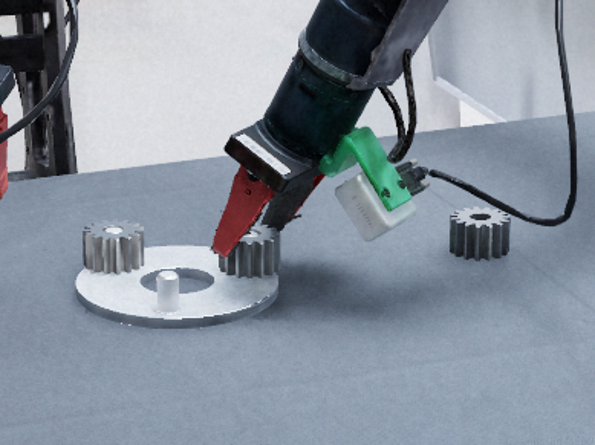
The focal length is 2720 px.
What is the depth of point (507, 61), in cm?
379.3
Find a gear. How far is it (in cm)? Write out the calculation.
Location: (100, 251)
Edges: (82, 246), (143, 246)
Size in pixels = 143 - 82 = 61 px
Physical size ≈ 4.1 cm
Depth = focal length · physical size / size in pixels = 2720 · 4.1 / 61 = 182.8 cm
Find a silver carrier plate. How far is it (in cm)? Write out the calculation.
Location: (118, 302)
Edges: (76, 287), (278, 287)
Size in pixels = 278 - 76 = 202 px
Physical size ≈ 13.6 cm
Depth = focal length · physical size / size in pixels = 2720 · 13.6 / 202 = 183.1 cm
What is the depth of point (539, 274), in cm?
188.1
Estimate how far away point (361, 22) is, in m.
1.718
